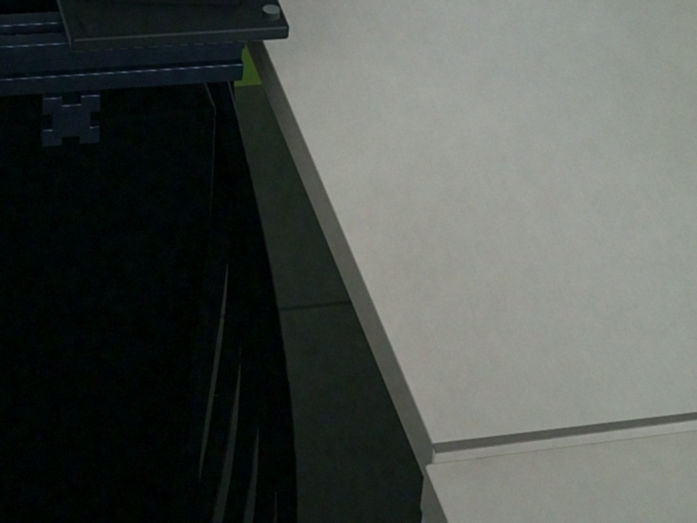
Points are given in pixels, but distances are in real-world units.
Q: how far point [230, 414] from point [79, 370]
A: I'd say 11 centimetres.
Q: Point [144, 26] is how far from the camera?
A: Roughly 120 centimetres.
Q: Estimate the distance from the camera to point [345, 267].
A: Around 113 centimetres.
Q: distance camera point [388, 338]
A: About 107 centimetres.
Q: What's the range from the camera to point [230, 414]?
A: Roughly 127 centimetres.
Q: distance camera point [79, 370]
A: About 134 centimetres from the camera.
